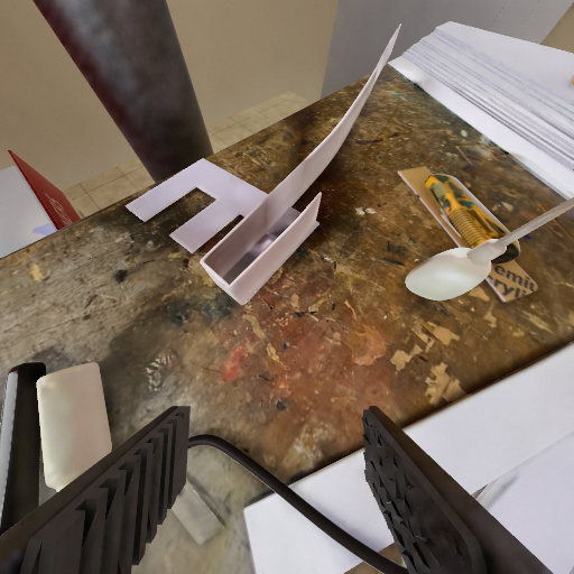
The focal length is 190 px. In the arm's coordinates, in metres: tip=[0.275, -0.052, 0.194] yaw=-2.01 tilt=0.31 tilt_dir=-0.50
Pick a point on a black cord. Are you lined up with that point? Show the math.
Black cord: at (355, 548)
Spot straight below the gripper: (279, 401)
Error right in the picture ≈ 0.047 m
Error up in the picture ≈ -0.075 m
Picture right, in the arm's axes = (cos(yaw), sin(yaw)) = (cos(-2.01), sin(-2.01)) = (-0.425, -0.905)
Picture up, in the arm's axes = (-sin(yaw), cos(yaw)) = (0.905, -0.425)
Move = error right * picture right + error up * picture up = 0.047 * (-0.425, -0.905) + (-0.075) * (0.905, -0.425) = (-0.088, -0.011) m
Goal = tip + move = (0.275, -0.052) + (-0.088, -0.011) = (0.187, -0.063) m
Distance to move = sqrt((-0.088)^2 + (-0.011)^2) = 0.089 m
Lined up (within 0.02 m)? 0.089 >= 0.02, so no
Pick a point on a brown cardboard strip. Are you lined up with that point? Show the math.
Brown cardboard strip: at (514, 288)
Spot straight below the gripper: (279, 401)
Error right in the picture ≈ 0.250 m
Error up in the picture ≈ 0.104 m
Picture right, in the arm's axes = (cos(yaw), sin(yaw)) = (cos(-2.01), sin(-2.01)) = (-0.425, -0.905)
Picture up, in the arm's axes = (-sin(yaw), cos(yaw)) = (0.905, -0.425)
Move = error right * picture right + error up * picture up = 0.250 * (-0.425, -0.905) + 0.104 * (0.905, -0.425) = (-0.012, -0.270) m
Goal = tip + move = (0.275, -0.052) + (-0.012, -0.270) = (0.263, -0.322) m
Distance to move = sqrt((-0.012)^2 + (-0.270)^2) = 0.270 m
Lined up (within 0.02 m)? 0.270 >= 0.02, so no
